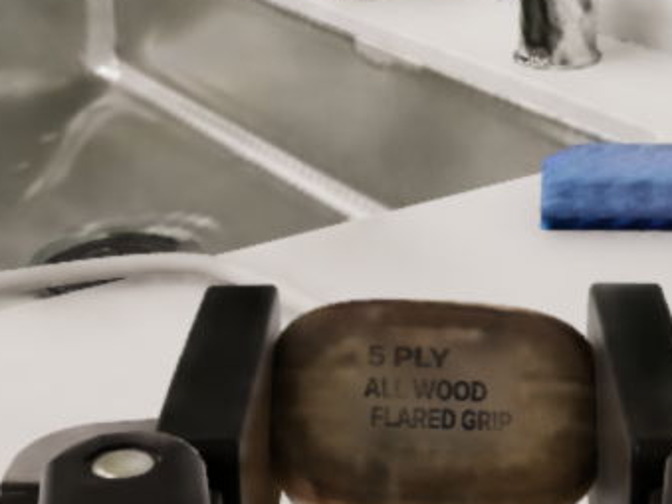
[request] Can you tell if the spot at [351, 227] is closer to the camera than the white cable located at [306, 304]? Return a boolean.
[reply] False
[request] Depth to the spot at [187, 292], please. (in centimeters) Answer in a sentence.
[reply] In this image, the depth of the spot at [187, 292] is roughly 63.3 centimeters.
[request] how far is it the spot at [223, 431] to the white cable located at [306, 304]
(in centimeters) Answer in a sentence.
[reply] The vector from the spot at [223, 431] to the white cable located at [306, 304] has a length of 47.0 centimeters.
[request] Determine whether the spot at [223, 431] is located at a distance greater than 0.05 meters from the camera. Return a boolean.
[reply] True
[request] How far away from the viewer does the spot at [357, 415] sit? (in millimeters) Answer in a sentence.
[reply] From the viewpoint of this photo, the spot at [357, 415] is 149 millimeters away.
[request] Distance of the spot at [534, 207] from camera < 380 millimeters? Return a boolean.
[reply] False
